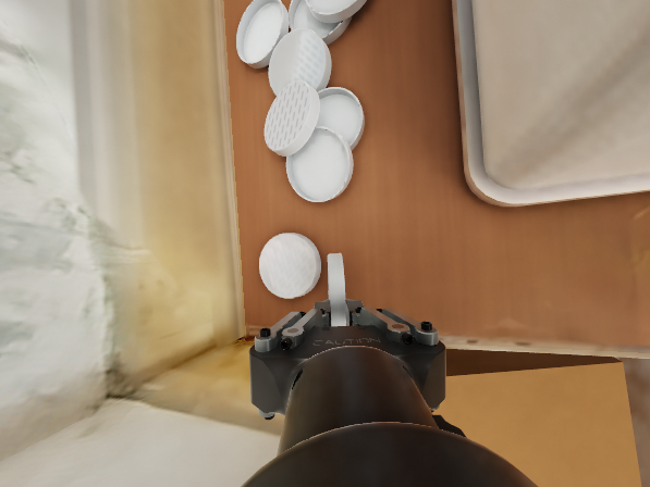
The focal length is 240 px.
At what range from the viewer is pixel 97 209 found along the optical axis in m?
0.243

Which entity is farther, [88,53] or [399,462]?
[88,53]

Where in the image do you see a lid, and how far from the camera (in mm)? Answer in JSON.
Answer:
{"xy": [262, 36], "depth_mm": 344}

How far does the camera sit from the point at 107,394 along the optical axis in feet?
0.767

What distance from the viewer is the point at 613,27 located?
84mm

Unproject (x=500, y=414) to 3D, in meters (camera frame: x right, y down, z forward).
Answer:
(0.234, 0.228, 0.319)

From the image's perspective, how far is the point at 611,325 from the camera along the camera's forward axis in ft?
0.711

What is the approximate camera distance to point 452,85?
265 mm

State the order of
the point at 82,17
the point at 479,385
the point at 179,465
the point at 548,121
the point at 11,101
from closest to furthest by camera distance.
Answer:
1. the point at 548,121
2. the point at 179,465
3. the point at 11,101
4. the point at 82,17
5. the point at 479,385

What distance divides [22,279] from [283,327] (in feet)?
0.741

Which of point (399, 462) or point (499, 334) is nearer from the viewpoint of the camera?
point (399, 462)

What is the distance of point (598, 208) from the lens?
0.724 ft

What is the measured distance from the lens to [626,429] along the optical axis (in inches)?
12.36

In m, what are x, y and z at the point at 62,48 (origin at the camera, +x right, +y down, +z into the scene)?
(-0.249, -0.186, 0.232)

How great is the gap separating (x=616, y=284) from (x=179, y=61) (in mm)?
578

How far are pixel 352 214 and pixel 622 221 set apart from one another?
0.252m

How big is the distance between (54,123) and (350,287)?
0.332 m

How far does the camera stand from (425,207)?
0.274m
